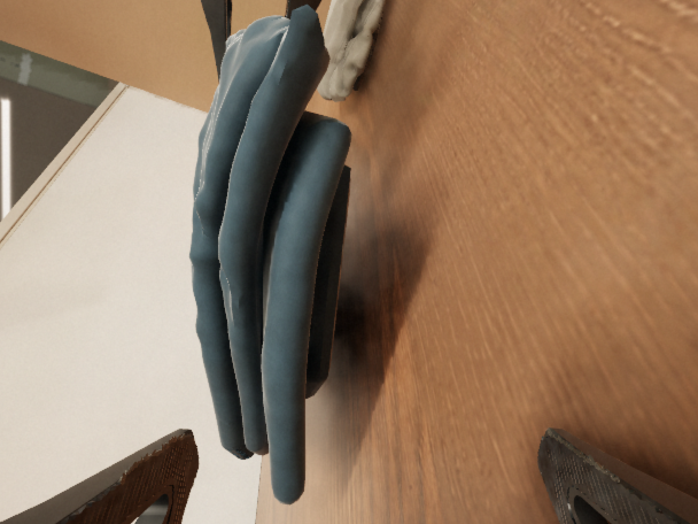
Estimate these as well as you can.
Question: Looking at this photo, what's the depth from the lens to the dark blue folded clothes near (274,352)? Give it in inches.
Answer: ~5.4 inches

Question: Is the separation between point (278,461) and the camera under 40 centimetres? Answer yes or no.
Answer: yes

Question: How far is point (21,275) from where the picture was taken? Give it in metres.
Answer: ~0.452 metres

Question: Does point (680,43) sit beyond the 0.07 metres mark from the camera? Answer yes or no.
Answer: yes

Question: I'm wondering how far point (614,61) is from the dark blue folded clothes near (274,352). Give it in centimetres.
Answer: ~15.8 centimetres

